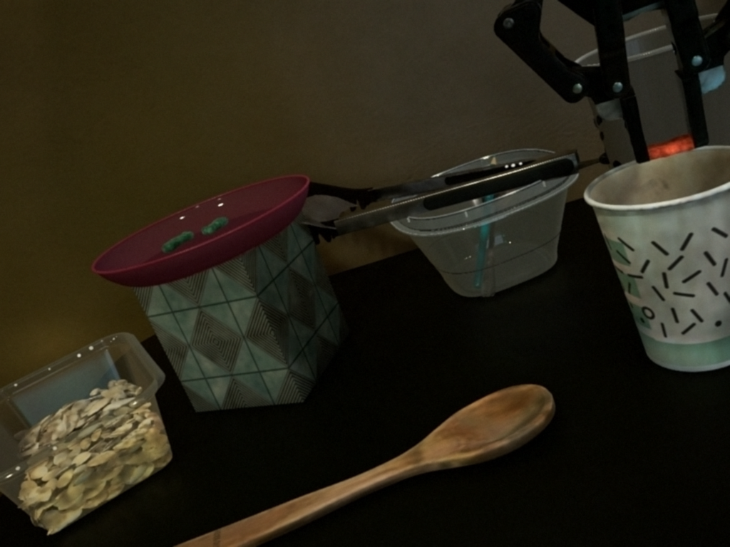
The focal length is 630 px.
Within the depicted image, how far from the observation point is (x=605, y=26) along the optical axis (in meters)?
0.30

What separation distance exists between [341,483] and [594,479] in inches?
5.61

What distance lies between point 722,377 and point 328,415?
0.845 feet

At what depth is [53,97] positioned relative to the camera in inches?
27.24

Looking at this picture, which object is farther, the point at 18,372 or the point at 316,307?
the point at 18,372

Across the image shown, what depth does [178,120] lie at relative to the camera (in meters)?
0.69

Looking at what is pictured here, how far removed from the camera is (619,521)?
292 mm

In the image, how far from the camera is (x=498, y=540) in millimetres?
306

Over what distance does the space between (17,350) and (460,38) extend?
670 mm

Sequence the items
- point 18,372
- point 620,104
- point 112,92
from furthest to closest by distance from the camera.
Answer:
point 18,372
point 112,92
point 620,104

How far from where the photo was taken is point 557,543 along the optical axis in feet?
0.96

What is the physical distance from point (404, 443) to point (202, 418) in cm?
20.7

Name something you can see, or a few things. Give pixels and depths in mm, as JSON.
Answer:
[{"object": "orange sweet", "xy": [661, 152], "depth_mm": 331}, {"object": "wooden spoon", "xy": [476, 423], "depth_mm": 381}]

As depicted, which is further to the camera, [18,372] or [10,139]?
[18,372]

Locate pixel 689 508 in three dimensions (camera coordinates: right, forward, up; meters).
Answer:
(0.147, 0.285, -0.107)

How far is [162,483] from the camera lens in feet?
1.50

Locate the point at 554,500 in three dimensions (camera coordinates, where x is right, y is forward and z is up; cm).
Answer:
(9.6, 31.7, -11.4)

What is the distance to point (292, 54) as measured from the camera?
2.163ft
